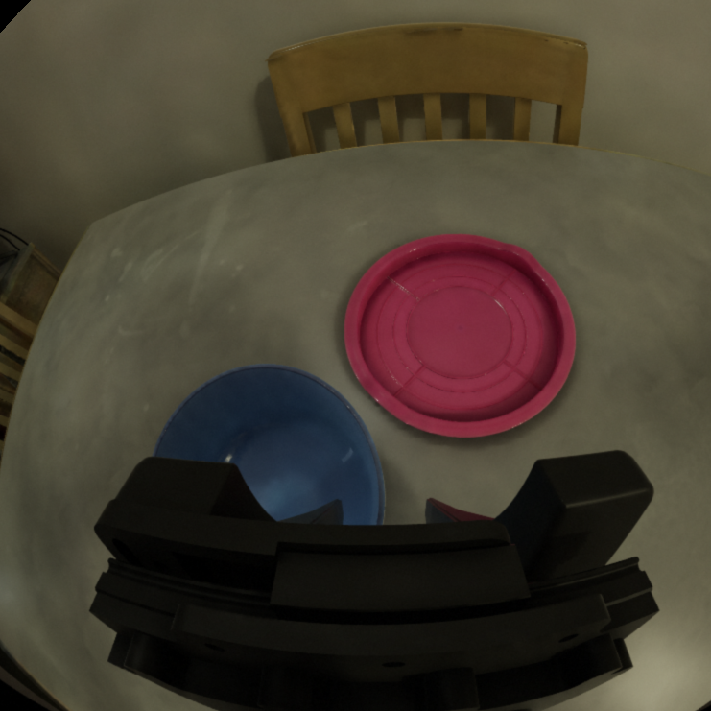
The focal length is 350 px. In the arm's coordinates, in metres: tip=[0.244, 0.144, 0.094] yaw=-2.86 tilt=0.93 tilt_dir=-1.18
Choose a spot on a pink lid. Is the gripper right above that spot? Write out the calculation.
Pink lid: at (479, 301)
Where the gripper would land: (399, 509)
Error right in the picture ≈ 0.070 m
Error up in the picture ≈ 0.156 m
Picture right, in the arm's axes = (cos(yaw), sin(yaw)) = (cos(-2.86), sin(-2.86)) = (-0.961, -0.278)
Picture up, in the arm's axes = (-sin(yaw), cos(yaw)) = (0.278, -0.961)
Move = error right × picture right + error up × picture up = 0.070 × (-0.961, -0.278) + 0.156 × (0.278, -0.961) = (-0.024, -0.169) m
Target = tip + move = (0.244, 0.144) + (-0.024, -0.169) = (0.220, -0.025) m
Distance to move = √((-0.024)² + (-0.169)²) = 0.171 m
Lined up (within 0.02 m)? 0.171 ≥ 0.02, so no
